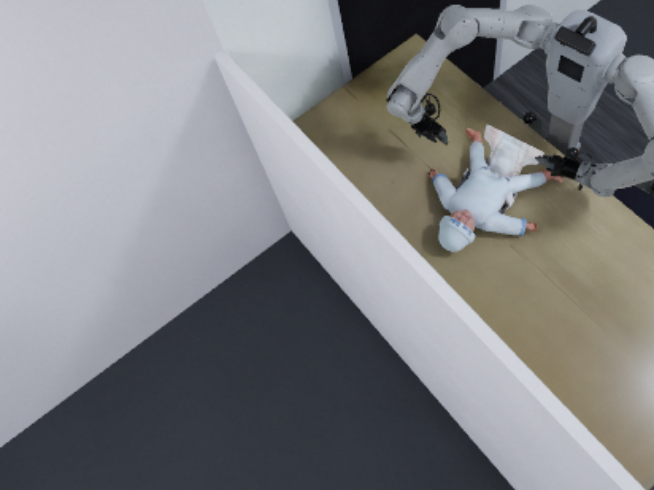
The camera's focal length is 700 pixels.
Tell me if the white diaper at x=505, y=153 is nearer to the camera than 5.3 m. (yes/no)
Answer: Yes.
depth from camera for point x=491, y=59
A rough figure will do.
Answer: 3.6 m.
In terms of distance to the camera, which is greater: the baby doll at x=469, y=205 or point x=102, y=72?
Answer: The baby doll at x=469, y=205.
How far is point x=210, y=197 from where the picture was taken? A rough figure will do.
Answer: 2.9 m.
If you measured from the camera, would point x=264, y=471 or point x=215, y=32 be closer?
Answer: Point x=215, y=32.
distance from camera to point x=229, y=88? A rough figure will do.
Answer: 2.5 m.
